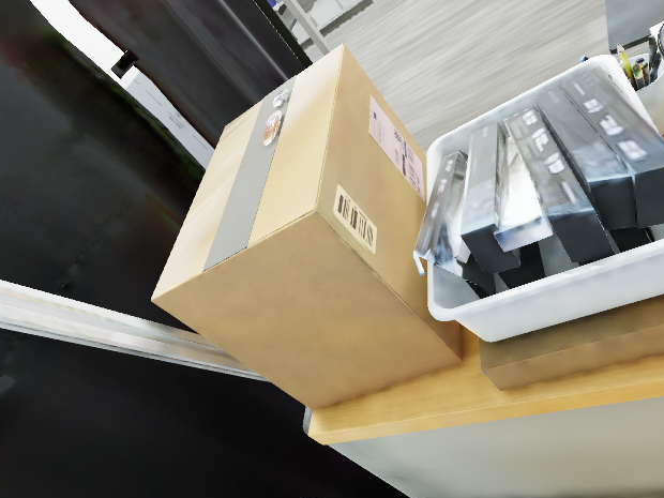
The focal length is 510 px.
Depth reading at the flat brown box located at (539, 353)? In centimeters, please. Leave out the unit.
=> 53.4
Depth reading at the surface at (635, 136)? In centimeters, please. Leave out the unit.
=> 47.0
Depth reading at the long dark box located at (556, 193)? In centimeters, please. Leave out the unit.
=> 46.6
